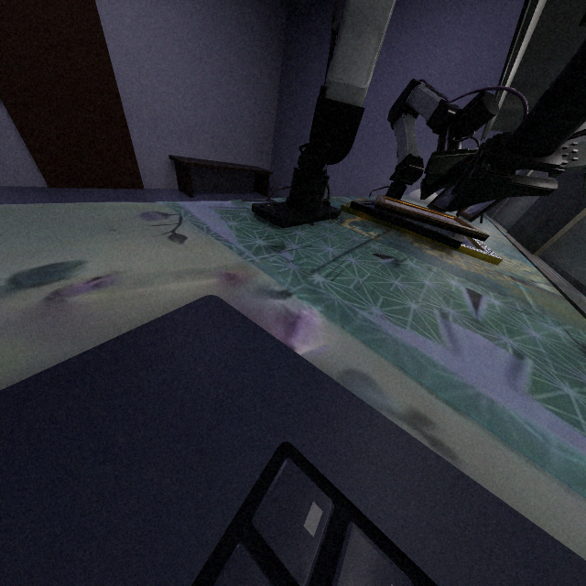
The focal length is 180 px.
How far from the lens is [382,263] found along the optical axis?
0.254 m

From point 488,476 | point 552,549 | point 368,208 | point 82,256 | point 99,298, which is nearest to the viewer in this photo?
point 552,549

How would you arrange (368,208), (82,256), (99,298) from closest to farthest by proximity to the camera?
(99,298) < (82,256) < (368,208)

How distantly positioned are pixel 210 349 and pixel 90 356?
0.139 feet

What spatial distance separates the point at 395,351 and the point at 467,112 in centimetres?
74.2

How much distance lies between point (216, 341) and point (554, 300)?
18.95 inches

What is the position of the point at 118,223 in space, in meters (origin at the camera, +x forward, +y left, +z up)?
(0.189, 0.180, 0.071)

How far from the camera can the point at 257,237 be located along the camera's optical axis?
234 millimetres

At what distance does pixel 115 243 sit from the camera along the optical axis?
16.2 centimetres

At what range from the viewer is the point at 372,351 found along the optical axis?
128mm

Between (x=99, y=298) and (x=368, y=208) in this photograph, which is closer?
(x=99, y=298)

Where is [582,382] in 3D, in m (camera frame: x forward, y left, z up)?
(0.149, -0.236, -0.073)

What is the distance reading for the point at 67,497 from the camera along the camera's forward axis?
44 millimetres

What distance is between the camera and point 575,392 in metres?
0.138

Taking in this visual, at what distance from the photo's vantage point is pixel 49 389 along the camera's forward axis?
0.196 feet

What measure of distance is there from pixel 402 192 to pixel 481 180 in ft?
1.687

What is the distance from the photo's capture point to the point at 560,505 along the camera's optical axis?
0.266 ft

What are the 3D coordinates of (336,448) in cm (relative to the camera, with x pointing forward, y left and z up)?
(6.0, -1.4, -5.1)

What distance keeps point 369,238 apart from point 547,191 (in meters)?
0.235

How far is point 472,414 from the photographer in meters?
0.106

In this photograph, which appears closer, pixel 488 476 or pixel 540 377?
pixel 488 476

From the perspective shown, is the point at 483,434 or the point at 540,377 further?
the point at 540,377

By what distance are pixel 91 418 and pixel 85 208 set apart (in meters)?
0.255
